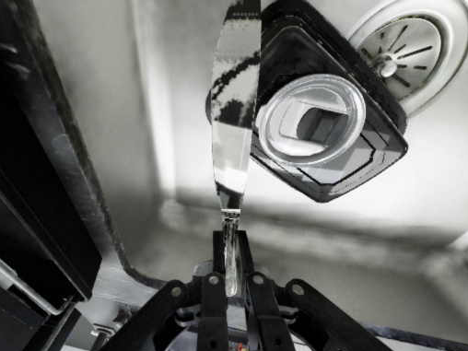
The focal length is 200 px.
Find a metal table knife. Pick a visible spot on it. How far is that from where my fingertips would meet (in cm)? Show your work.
Where the fingertips would meet: pixel (229, 242), depth ≈ 14.8 cm
Metal table knife: pixel (230, 156), depth ≈ 10.4 cm
Ahead = object depth − fingertip depth = 10.4 − 14.8 = -4.4 cm
Right of the fingertips ≈ -0.3 cm
Down from the fingertips ≈ -5.8 cm
Distance = √(ahead² + right² + down²) = √((-4.4)² + (-0.3)² + (-5.8)²) = 7.3 cm
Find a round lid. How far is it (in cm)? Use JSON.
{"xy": [314, 113], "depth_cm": 18.1}
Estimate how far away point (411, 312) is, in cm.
28.2
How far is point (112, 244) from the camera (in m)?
0.221
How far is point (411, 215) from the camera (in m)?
0.300
